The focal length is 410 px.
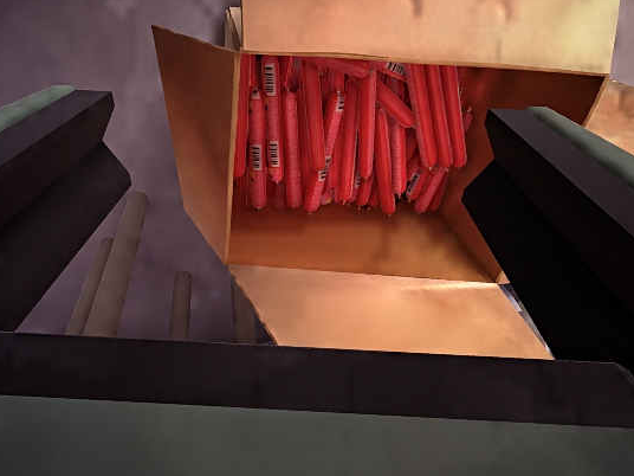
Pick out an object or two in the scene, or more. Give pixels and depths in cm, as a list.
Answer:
- red sausage (363, 145): 46.2 cm

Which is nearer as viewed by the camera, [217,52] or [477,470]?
[477,470]

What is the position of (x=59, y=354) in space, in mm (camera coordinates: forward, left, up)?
(27, 18, -8)

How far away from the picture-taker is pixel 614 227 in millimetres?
50

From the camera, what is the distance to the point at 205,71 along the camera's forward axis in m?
0.295

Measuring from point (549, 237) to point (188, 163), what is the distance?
346 millimetres

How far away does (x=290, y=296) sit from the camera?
1.171 feet

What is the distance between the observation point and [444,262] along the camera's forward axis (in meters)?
0.467

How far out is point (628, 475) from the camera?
24mm

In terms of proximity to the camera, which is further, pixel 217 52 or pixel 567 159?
pixel 217 52

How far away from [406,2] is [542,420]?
1.013ft

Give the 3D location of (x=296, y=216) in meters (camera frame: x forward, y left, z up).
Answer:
(0.513, 0.027, 0.027)

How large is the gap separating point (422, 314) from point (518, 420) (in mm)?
370

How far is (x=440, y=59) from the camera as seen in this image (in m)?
0.293

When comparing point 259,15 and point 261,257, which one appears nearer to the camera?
point 259,15

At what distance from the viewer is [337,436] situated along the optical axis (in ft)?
0.079

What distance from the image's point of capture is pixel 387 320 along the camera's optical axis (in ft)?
1.193
